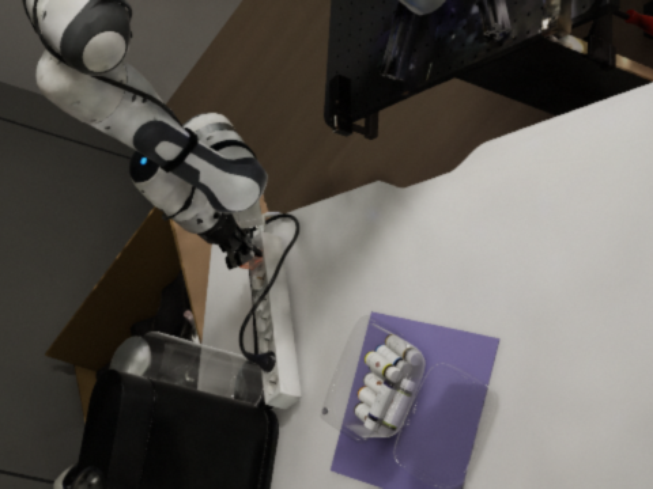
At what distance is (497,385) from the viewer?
3.005 meters

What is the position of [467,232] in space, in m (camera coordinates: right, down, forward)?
(0.214, -0.018, 3.151)

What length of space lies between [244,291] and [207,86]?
187.6cm

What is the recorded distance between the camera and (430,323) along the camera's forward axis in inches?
124.56

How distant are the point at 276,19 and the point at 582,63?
194.6cm

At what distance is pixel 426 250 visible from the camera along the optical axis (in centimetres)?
322.3

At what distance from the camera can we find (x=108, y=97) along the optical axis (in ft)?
10.059

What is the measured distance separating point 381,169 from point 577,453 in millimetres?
1922

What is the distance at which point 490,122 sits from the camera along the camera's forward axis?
4.406 metres

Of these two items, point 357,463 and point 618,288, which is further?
point 357,463

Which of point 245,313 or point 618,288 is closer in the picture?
point 618,288

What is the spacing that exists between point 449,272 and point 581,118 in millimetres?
330

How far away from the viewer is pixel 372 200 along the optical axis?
3.375 m

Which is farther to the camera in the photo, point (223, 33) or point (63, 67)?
point (223, 33)

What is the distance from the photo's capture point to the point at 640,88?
291.5 centimetres

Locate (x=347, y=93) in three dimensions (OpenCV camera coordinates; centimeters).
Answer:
(3.5, -25.1, 343.1)

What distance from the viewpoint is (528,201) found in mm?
3052
